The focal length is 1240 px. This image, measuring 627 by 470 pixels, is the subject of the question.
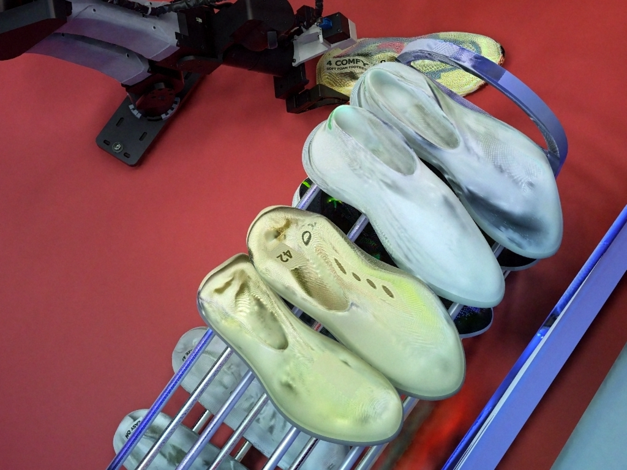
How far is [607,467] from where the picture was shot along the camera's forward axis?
1.082 m

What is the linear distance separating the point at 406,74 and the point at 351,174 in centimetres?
12.8

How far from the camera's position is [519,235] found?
1296mm

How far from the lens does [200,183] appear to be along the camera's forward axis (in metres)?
1.737

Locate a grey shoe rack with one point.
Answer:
[444,55]

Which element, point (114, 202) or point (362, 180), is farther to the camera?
point (114, 202)

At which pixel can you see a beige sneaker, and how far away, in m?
(342, 393), 1.244 m

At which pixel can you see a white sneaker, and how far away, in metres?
(385, 196), 1.287 metres

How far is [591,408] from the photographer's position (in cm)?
156.7

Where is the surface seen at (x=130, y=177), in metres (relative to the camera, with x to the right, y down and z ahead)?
(-0.256, -0.081, 1.743)

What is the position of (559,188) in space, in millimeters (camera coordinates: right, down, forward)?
(341, -65, 1720)

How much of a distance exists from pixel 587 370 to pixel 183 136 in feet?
2.107

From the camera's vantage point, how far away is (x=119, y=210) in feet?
5.672

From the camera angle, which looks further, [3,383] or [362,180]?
[3,383]

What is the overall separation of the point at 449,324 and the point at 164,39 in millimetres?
527

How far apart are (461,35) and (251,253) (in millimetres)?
612

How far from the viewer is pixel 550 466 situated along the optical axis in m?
1.612

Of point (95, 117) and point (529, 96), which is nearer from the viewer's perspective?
point (529, 96)

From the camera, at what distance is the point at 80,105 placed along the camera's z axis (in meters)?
1.776

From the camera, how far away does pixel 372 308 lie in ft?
4.139
